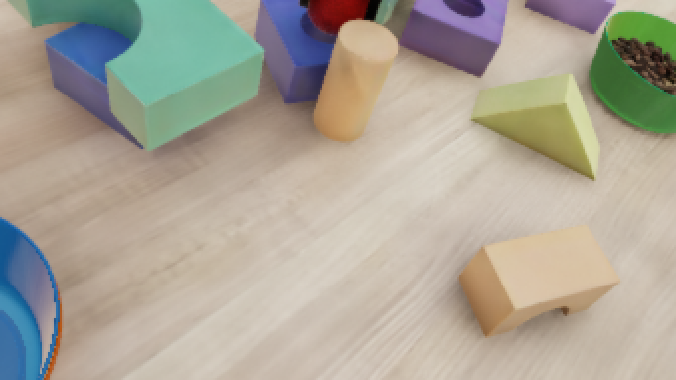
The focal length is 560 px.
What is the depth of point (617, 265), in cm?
37.2
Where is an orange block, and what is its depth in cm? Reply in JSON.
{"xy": [521, 293], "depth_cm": 29.2}
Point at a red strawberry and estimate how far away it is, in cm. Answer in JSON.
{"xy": [344, 0], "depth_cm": 35.1}
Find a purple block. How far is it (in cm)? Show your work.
Position in the image: (440, 16)
Opposite edges: (413, 4), (500, 39)
Size in the image = sqrt((500 - 413)^2 + (39 - 4)^2) = 94 px
True size ≈ 7.4 cm
Distance from the camera = focal length * true size / size in the image = 560 * 7.4 / 94 = 44.1 cm
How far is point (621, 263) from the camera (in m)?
0.374
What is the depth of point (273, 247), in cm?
31.7
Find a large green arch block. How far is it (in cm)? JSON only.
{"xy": [148, 86], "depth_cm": 27.4}
